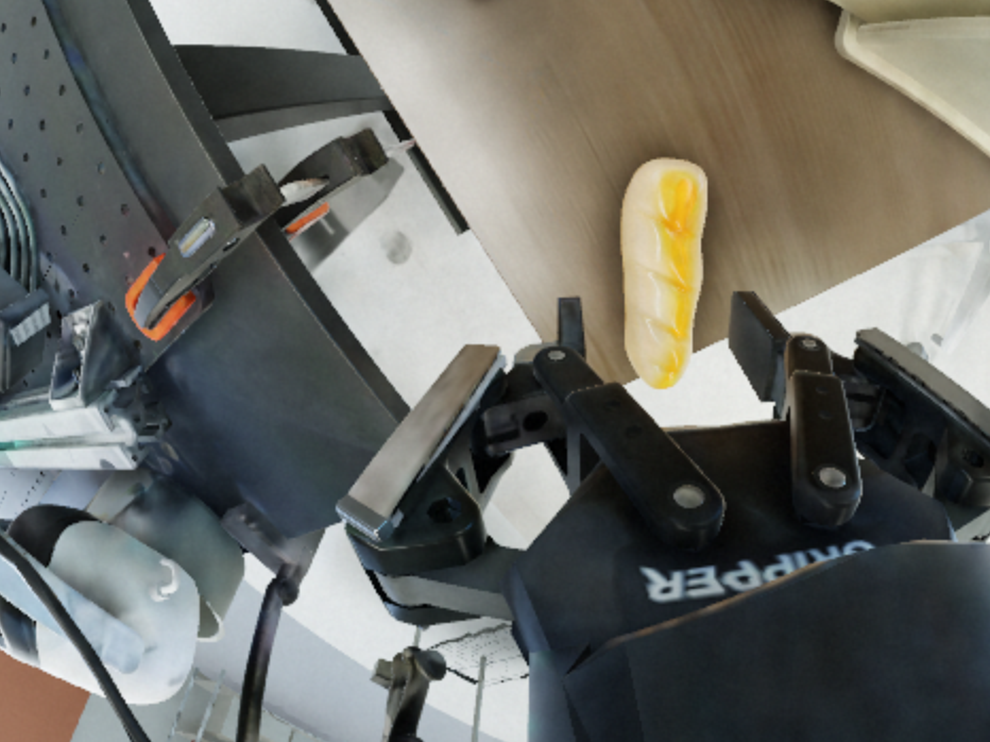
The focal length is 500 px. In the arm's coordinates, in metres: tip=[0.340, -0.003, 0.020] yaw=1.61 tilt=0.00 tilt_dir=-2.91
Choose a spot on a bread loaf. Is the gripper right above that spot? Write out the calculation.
Bread loaf: at (655, 288)
Spot straight below the gripper: (643, 284)
Gap right in the image ≈ 0.004 m
Gap up in the image ≈ -0.001 m
Image right, in the arm's axes = (cos(yaw), sin(yaw)) = (cos(1.61), sin(1.61)) = (-0.039, 0.999)
Image up, in the arm's axes = (-sin(yaw), cos(yaw)) = (-0.999, -0.039)
Move = gap right × image right + gap up × image up = 0.004 × (-0.039, 0.999) + (-0.001) × (-0.999, -0.039) = (0.001, 0.004) m
Target = tip + move = (0.340, -0.003) + (0.001, 0.004) = (0.341, 0.001) m
Distance to move = √(0.001² + 0.004²) = 0.004 m
Lined up (within 0.02 m)? 0.004 < 0.02, so yes
